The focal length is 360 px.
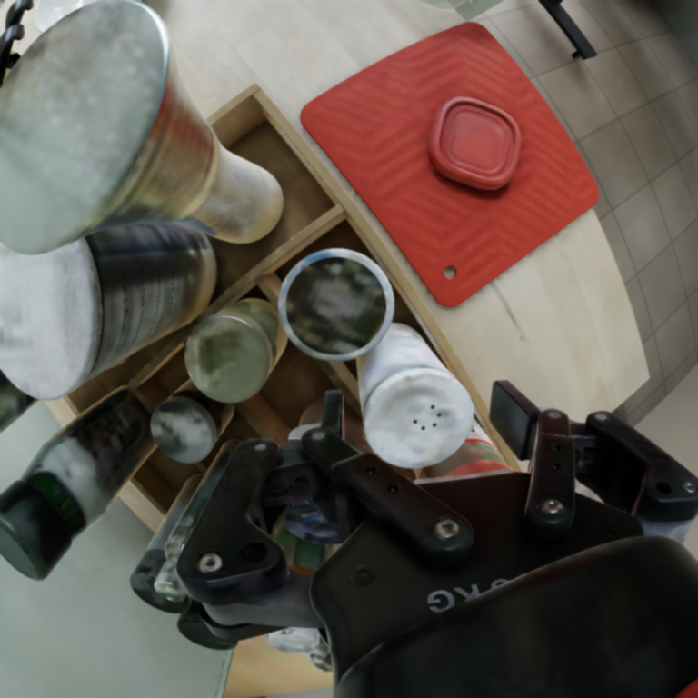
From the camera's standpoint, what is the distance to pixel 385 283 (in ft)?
0.53

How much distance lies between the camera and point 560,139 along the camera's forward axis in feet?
0.72

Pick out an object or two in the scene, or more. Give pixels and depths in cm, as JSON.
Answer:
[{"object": "jar", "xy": [184, 421], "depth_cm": 19.8}, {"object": "red silicone mat", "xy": [351, 131], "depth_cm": 22.0}, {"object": "grinder", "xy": [244, 216], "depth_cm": 17.4}]

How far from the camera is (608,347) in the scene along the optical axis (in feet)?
0.88

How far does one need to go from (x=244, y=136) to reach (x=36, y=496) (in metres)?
0.26

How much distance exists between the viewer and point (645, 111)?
928 millimetres

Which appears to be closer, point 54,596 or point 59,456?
point 59,456

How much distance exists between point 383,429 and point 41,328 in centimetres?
15.6

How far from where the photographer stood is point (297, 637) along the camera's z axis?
6.00 inches

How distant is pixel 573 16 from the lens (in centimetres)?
82.2

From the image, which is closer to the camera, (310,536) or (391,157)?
(310,536)

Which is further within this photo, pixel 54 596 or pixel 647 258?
pixel 647 258

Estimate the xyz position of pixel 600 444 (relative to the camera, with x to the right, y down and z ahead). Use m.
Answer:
(0.092, 0.035, 0.104)

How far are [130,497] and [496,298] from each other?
40.2 centimetres

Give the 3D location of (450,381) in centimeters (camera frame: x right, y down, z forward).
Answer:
(4.4, 1.4, 14.9)

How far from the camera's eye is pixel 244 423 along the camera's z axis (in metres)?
0.26

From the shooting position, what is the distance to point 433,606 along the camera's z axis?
0.05 metres

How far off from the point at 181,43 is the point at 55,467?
1.067 ft
